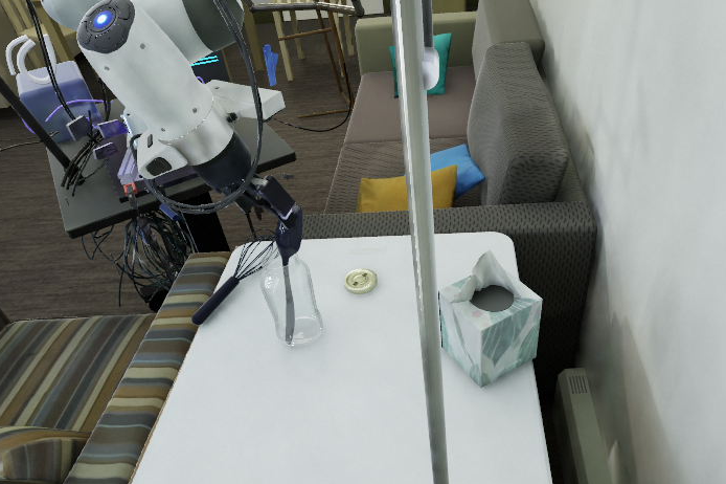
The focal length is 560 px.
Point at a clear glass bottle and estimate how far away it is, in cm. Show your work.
Position in the image: (291, 281)
Edge pixels: (267, 302), (313, 290)
Span in the image = sqrt((313 - 267)^2 + (302 - 290)^2) = 48 px
True span ≈ 7.9 cm
Depth = focal length * true span / span in the image = 560 * 7.9 / 48 = 92.2 cm
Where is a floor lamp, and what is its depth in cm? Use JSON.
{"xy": [415, 60], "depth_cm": 26.6}
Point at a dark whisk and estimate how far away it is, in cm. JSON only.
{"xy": [214, 301], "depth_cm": 106.6}
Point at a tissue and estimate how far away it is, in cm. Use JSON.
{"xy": [490, 270], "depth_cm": 83.0}
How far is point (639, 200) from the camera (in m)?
1.005
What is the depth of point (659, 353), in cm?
92.5
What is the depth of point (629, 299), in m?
1.081
